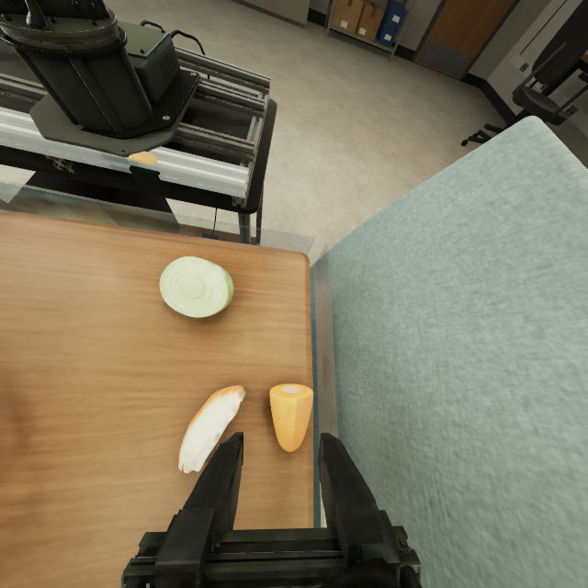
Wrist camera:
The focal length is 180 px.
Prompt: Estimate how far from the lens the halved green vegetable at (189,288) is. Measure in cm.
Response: ~15.0 cm.

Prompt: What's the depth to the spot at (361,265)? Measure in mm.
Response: ~244 mm.

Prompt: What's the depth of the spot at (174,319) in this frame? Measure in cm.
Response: ~16.9 cm.

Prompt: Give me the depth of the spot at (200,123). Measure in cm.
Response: ~32.7 cm.

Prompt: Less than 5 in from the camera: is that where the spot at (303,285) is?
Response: Nope.

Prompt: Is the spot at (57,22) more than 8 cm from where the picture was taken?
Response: Yep.

